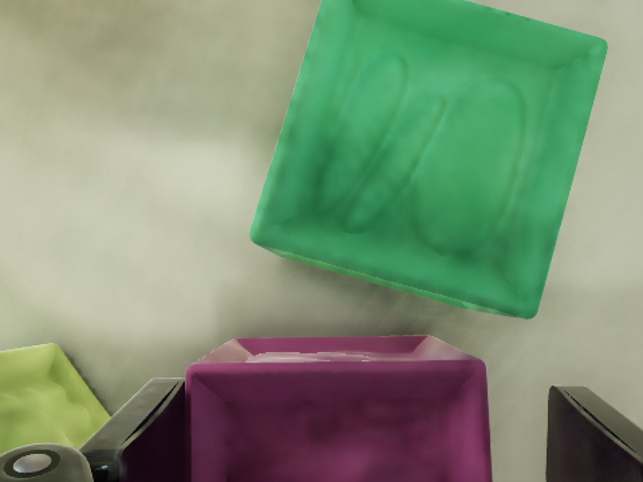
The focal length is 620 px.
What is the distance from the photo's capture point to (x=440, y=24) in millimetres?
117

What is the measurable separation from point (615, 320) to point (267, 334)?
0.307 feet

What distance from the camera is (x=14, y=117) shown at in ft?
0.562

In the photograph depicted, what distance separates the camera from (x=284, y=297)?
6.53 inches

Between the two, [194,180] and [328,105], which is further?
[194,180]

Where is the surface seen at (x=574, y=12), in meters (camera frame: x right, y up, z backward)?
(0.070, 0.064, -0.170)

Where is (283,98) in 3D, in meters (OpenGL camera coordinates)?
(-0.010, 0.039, -0.170)

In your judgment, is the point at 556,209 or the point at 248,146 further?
the point at 248,146

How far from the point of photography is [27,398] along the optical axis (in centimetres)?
14.0

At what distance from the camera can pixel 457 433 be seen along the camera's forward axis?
0.367 ft

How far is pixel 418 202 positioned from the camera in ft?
0.375

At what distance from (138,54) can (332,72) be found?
7.9 cm

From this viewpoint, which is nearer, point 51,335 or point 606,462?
point 606,462

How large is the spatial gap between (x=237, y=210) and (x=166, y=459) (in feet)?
0.262

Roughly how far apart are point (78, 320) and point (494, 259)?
11.2 cm

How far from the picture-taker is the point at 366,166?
0.381 feet

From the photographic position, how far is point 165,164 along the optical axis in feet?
0.556
